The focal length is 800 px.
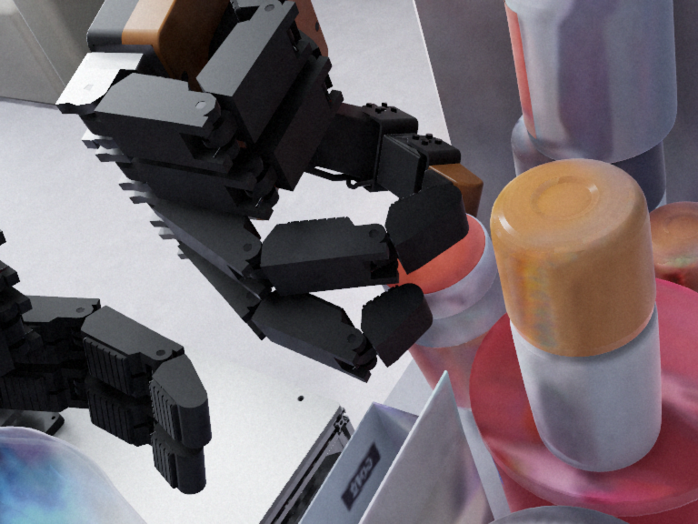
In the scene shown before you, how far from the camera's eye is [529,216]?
0.637 feet

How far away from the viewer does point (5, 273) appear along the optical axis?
32.1 centimetres

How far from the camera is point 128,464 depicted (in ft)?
3.570

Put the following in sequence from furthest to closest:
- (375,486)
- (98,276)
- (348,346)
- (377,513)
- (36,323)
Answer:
(98,276) → (36,323) → (348,346) → (375,486) → (377,513)

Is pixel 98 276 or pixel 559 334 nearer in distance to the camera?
pixel 559 334

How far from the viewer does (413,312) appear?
322 millimetres

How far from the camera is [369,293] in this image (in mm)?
1782

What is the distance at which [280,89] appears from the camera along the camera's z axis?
30.7cm

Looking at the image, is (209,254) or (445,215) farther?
(209,254)

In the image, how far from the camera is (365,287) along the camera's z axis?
5.900 ft

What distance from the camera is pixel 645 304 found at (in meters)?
0.202

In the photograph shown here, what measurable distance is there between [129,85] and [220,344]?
1.544 metres

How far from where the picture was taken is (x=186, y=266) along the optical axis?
2.056 meters

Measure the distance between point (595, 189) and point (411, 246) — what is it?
0.393 feet

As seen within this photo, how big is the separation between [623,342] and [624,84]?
130 millimetres

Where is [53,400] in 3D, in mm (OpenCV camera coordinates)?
(-143, 67, 385)

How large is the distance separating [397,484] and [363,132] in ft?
0.796

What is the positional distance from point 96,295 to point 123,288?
0.076 metres

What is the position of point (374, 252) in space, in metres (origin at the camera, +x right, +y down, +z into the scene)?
(0.010, -0.004, 0.303)

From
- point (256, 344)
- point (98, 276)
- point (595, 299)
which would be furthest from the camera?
point (98, 276)

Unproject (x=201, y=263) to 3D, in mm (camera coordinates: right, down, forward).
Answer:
(-67, 1, 360)

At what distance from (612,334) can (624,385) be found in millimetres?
22
